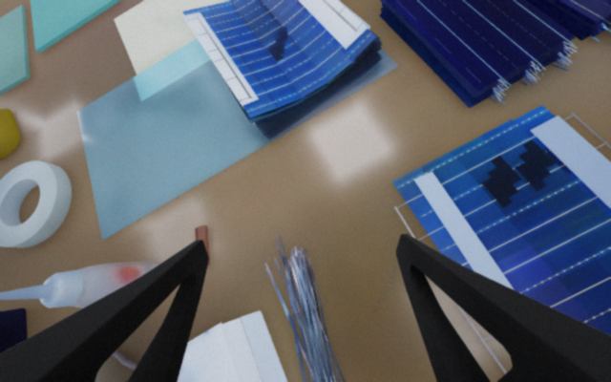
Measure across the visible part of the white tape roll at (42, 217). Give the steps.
Real size ~ 12.1 cm
Edge pixels: (35, 160), (35, 244)
Size in the image = 244 - 160 = 84 px
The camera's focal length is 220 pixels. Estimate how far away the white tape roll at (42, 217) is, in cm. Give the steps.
Distance from the camera = focal length * real size / size in the image = 220 * 12.1 / 84 = 31.7 cm
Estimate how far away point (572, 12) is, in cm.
24.5
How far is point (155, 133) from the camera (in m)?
0.320
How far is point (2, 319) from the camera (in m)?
0.260
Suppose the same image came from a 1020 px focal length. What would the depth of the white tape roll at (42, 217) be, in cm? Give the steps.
Distance from the camera = focal length * real size / size in the image = 1020 * 12.1 / 84 = 146.9 cm
